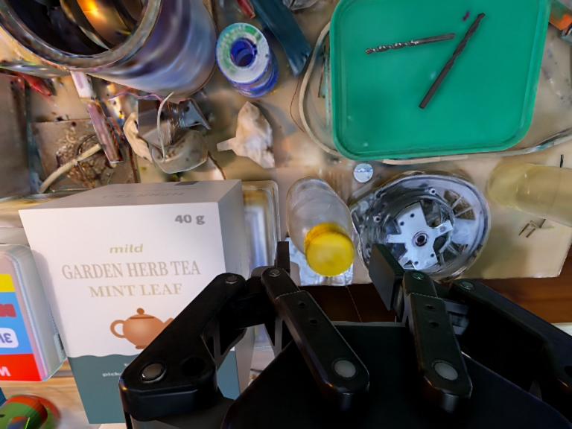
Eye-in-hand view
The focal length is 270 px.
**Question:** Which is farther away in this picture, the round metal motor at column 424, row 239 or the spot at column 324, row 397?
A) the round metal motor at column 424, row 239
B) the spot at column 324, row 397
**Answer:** A

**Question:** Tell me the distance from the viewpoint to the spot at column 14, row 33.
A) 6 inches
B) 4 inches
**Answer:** A

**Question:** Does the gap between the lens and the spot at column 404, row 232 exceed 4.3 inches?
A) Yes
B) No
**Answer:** A

